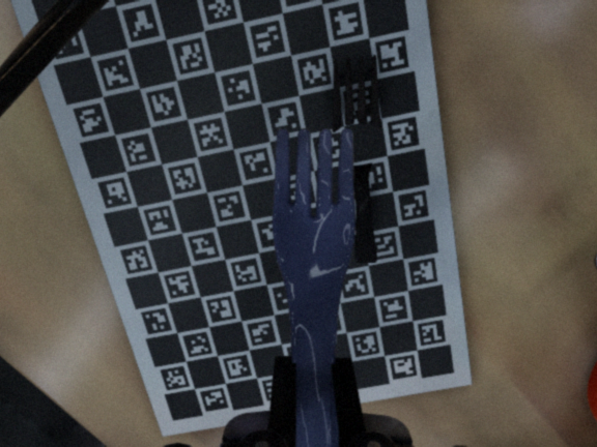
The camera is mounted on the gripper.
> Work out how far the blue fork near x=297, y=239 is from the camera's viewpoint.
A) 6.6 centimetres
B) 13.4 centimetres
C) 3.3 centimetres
B) 13.4 centimetres
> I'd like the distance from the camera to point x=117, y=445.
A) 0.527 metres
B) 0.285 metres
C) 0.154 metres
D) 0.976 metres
B) 0.285 metres
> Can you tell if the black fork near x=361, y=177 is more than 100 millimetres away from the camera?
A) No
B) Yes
B) Yes
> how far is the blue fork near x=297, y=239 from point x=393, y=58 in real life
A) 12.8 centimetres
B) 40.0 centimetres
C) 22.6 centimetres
A) 12.8 centimetres
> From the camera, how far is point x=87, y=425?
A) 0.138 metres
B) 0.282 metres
B) 0.282 metres
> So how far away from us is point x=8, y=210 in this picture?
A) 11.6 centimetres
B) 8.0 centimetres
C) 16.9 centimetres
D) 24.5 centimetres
D) 24.5 centimetres
